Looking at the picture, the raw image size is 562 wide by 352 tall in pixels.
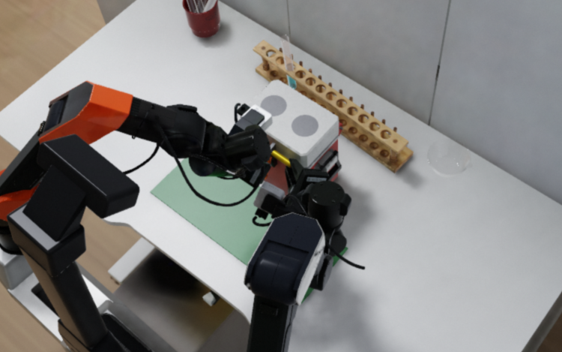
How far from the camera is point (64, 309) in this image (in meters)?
1.146

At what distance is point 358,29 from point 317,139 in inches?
12.42

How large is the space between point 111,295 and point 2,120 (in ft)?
1.620

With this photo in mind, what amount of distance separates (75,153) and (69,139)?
0.030 m

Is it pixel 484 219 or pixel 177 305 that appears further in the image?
pixel 177 305

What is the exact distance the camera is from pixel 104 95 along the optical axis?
3.838 ft

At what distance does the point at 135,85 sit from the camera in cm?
175.3

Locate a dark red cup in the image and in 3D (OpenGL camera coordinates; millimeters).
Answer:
(200,25), at (-186, 347, -1769)

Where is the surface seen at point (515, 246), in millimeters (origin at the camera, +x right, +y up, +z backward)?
(456, -137, -1488)

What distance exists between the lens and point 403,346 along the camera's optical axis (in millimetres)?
1401

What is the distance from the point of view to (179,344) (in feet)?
5.361

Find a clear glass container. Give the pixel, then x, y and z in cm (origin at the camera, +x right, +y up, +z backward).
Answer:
[440,151], at (33.4, 5.0, -159.7)

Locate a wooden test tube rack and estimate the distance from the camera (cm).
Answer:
(396, 154), 159.8 cm

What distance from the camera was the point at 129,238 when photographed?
240.7cm

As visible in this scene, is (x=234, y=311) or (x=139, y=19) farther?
(x=139, y=19)

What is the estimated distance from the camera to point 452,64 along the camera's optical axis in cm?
145.6

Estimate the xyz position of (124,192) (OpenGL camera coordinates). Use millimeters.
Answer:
(-196, -21, -975)

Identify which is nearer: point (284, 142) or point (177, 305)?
point (284, 142)

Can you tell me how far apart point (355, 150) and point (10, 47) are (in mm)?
1733

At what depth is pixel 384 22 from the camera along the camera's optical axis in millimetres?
1508
